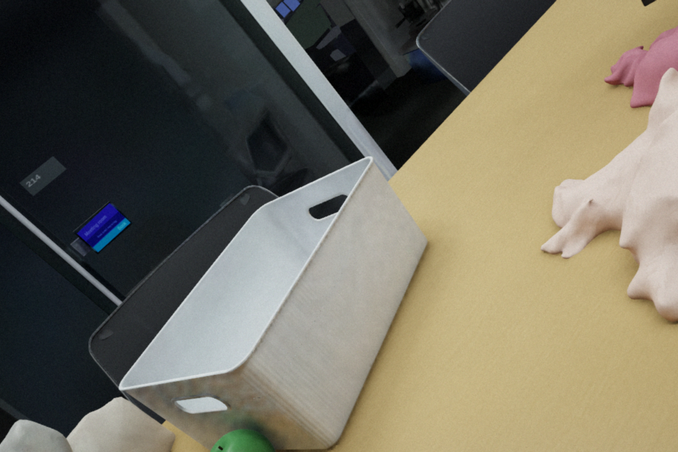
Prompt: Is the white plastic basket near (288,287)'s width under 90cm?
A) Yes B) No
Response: A)

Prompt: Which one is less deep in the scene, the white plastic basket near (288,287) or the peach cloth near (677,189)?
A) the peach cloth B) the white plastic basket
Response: A)

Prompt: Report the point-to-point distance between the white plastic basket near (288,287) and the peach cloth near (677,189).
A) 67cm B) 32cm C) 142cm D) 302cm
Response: A)

